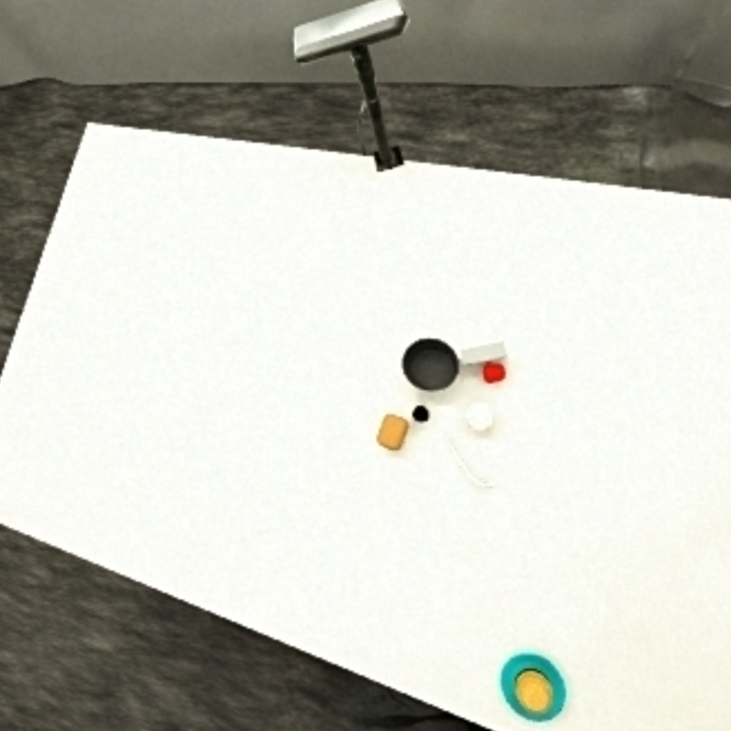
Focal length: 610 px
Give the 3D distance separating the dark grey pot at (422, 362) and the blue dish at (513, 700). I need it in cm. Round it.
Around 55 centimetres.
Give the 3D distance separating point (179, 589) and point (616, 406). I need it in cm. Round it.
Around 85 centimetres.
Give the 3D distance separating point (718, 241) and point (70, 587). I need it in cm. Round it.
Around 212 centimetres.
